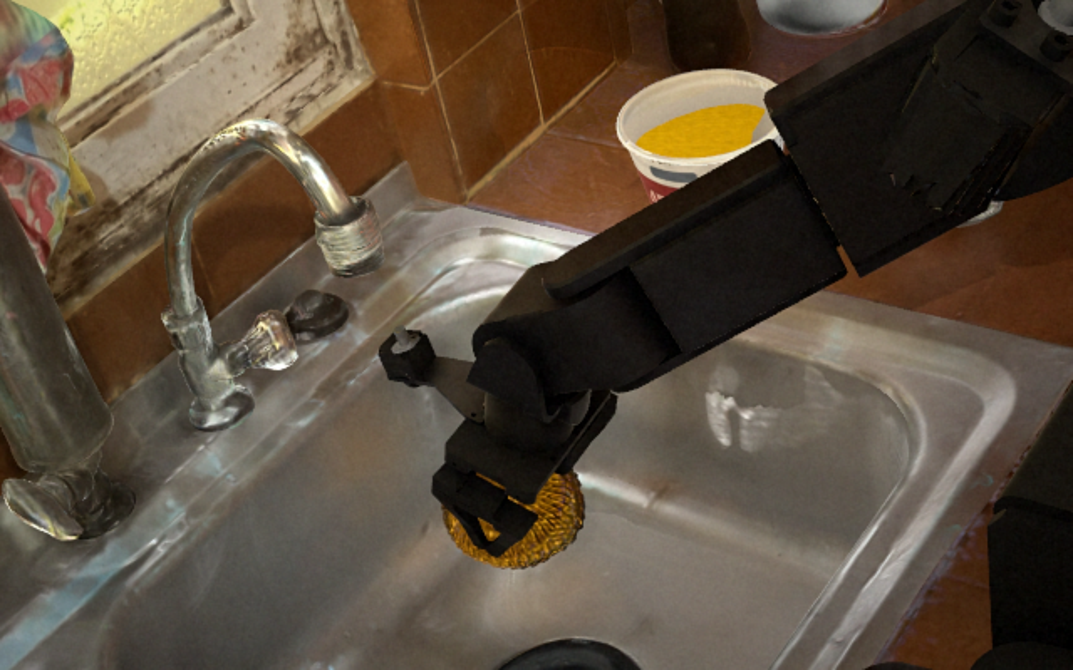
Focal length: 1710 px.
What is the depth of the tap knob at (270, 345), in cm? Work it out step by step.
True span ≈ 3.7 cm
Edges: (259, 314), (278, 369)
Span in the image = √((278 − 259)² + (369 − 314)²) = 58 px
Distance = focal length × true span ÷ span in the image = 1710 × 3.7 ÷ 58 = 109.1 cm
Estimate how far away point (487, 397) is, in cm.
103.9
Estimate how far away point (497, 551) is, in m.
1.097
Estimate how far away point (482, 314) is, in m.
1.165
